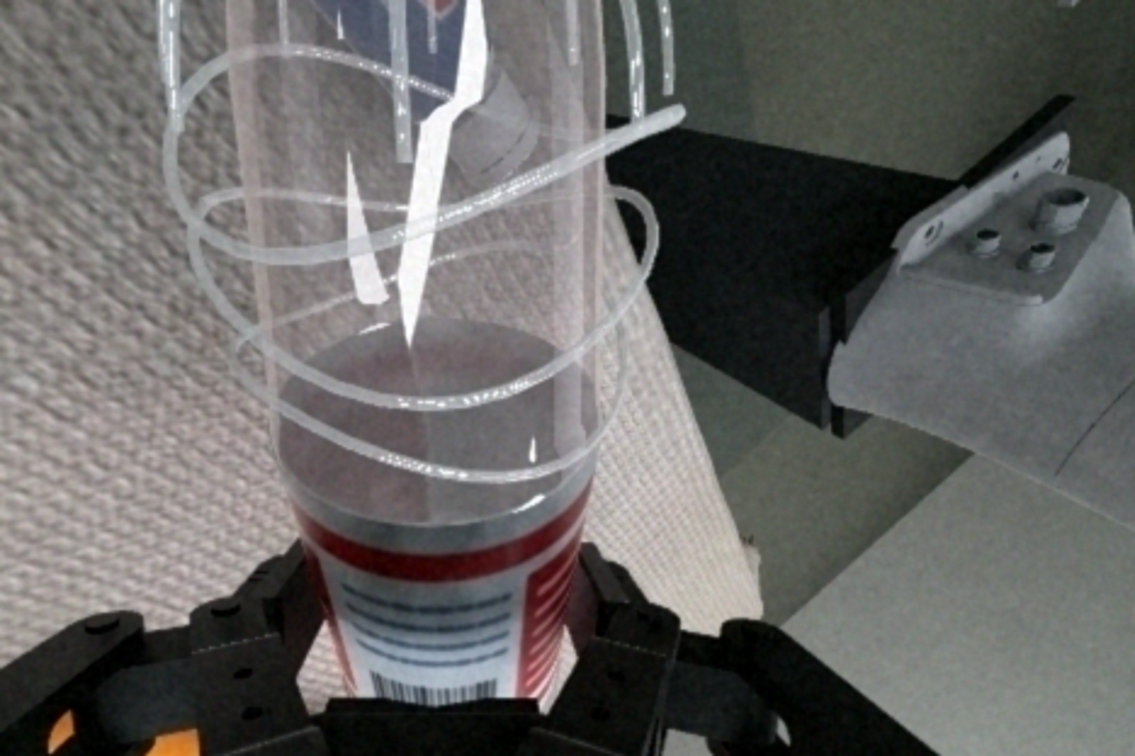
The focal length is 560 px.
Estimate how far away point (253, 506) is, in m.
0.249
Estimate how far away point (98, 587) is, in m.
0.234
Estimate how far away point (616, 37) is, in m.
0.936
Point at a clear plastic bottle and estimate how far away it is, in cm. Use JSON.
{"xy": [470, 305], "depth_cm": 6.6}
